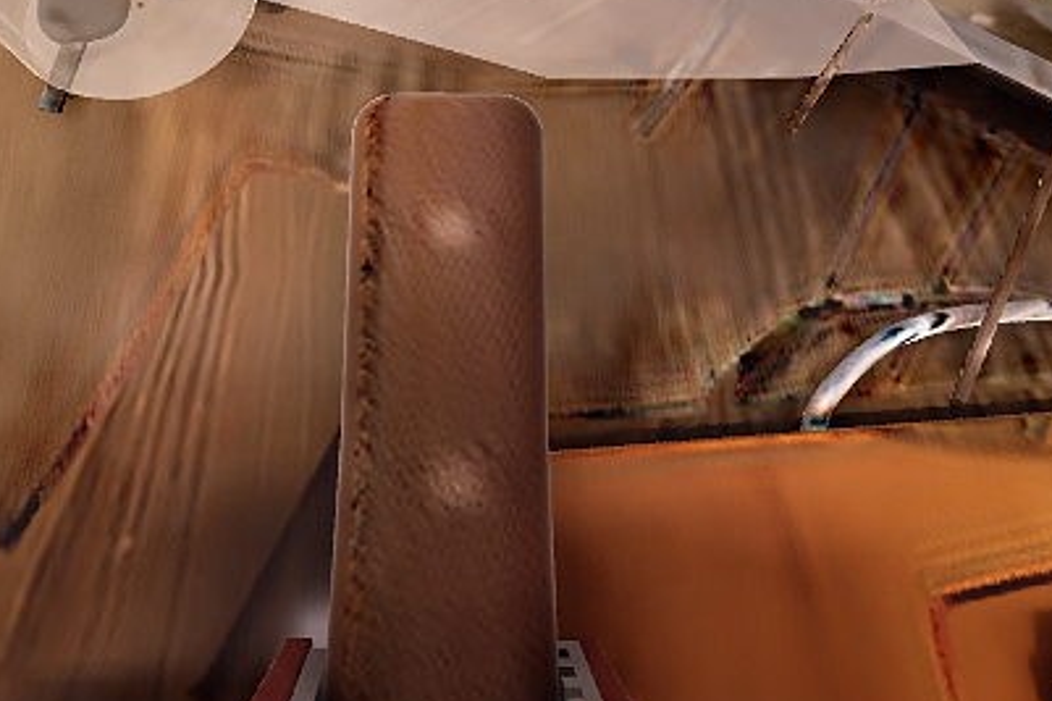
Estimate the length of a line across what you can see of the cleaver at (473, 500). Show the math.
Real span ≈ 3.0 cm
Opposite edges: (335, 500), (550, 500)
Span in the image = 550 - 335 = 215 px
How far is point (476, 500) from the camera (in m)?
0.079
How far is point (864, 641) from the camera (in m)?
0.109
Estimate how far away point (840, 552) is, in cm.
11.4
